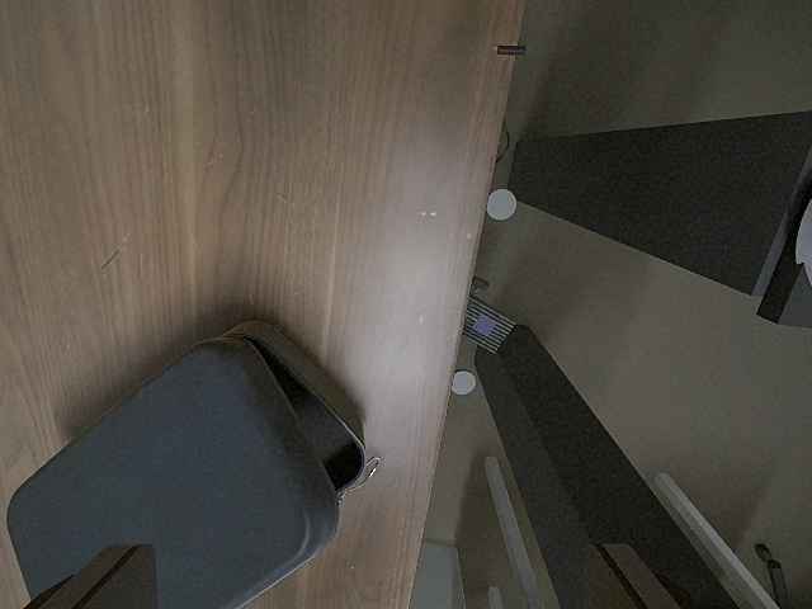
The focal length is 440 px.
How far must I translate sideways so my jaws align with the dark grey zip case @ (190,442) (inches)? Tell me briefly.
Estimate: 5.0 in to the left.
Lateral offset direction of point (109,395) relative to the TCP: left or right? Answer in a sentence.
For point (109,395), it's left.
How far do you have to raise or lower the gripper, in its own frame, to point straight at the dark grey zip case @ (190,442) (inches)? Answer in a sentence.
It's 1.7 in down in the gripper's frame.
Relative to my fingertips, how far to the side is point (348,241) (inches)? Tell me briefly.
Roughly 1.5 in to the left for point (348,241).
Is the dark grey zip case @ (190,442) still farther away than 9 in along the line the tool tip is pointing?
Nope.
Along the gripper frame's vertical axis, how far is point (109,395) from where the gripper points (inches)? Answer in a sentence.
You'd move 1.7 in down.
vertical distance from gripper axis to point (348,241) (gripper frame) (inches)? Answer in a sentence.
It's 3.3 in up.
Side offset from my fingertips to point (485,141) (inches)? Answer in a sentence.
I'd say 2.5 in to the right.
